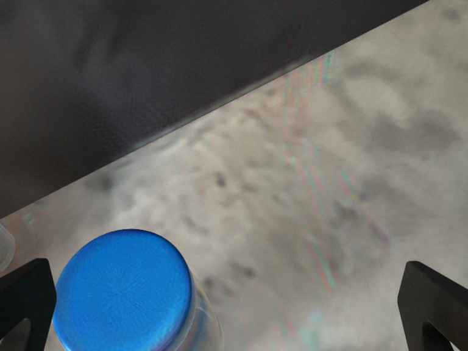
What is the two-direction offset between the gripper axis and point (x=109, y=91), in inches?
3.5 in to the left, 1.1 in down.

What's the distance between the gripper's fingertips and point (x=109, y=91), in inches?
9.8 in.

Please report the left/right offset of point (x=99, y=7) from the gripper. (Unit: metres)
0.084 m to the left.

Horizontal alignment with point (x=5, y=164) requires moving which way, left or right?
Left.

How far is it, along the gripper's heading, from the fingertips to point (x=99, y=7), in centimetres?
21.7 cm.

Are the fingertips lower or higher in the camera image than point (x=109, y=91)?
Lower.

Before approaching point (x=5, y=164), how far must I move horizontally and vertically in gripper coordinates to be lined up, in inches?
6.4 in to the left, 2.9 in down.

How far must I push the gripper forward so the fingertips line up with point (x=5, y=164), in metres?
0.202 m.

